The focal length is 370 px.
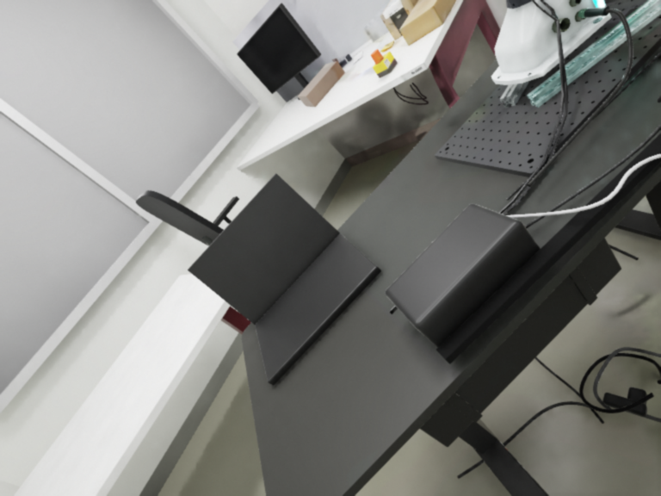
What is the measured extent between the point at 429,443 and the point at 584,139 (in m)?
1.052

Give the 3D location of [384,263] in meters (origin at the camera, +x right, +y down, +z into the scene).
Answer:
(0.116, 0.032, 0.794)

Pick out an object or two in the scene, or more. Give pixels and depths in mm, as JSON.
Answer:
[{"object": "parcel", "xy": [421, 22], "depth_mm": 1590}, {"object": "carton", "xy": [324, 78], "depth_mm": 2164}, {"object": "power pack", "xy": [435, 296], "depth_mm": 503}, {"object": "laptop", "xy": [244, 266], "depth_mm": 971}]

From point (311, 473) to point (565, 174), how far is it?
0.625m

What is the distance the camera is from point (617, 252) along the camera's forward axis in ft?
4.034

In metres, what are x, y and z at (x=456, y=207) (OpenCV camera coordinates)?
(0.253, -0.082, 0.742)

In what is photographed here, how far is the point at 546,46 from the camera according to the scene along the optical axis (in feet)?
2.252

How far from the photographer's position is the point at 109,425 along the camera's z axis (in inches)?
48.39

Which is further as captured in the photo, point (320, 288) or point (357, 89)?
point (357, 89)

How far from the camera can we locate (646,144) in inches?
20.87

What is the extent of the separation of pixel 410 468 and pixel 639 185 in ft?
3.642

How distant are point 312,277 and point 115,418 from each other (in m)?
0.886

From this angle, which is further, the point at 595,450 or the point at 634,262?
the point at 634,262

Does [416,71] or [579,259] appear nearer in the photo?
[579,259]

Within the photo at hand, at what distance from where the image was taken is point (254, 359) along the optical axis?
0.922 metres

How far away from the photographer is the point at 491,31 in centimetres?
186.4

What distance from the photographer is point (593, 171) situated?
565mm

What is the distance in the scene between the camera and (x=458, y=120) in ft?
3.153
